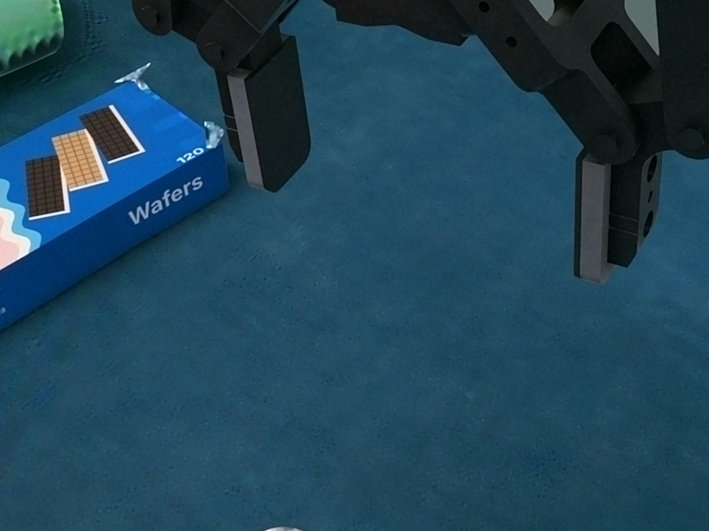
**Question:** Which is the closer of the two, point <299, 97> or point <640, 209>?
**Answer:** point <640, 209>

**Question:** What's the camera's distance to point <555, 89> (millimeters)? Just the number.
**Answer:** 266

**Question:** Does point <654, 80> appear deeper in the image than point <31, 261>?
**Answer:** no

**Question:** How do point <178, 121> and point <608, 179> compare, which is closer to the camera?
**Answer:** point <608, 179>

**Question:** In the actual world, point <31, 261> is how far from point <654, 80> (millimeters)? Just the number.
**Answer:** 462

